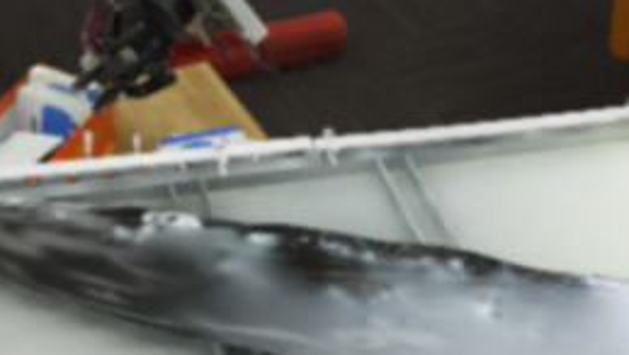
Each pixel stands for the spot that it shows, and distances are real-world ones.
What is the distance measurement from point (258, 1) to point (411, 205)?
234.4cm

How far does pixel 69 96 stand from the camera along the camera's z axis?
1317 millimetres

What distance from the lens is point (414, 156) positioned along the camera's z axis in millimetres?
804

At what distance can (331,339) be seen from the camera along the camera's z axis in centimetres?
65.3

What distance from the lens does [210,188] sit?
767 mm

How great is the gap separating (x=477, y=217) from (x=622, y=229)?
9.5 cm

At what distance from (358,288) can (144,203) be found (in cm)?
16.4

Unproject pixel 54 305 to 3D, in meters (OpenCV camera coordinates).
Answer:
(-0.154, 0.076, 0.679)

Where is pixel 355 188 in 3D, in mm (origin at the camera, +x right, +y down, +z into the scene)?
(27, 7, 787)

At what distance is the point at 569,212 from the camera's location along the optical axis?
791 millimetres

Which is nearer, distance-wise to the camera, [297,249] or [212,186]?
[297,249]

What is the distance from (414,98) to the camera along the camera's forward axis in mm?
2793

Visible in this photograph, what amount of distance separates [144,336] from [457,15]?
8.299 feet

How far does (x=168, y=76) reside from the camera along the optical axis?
129.3 centimetres

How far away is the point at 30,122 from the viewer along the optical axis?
132.4cm

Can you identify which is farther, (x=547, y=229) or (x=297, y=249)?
(x=547, y=229)
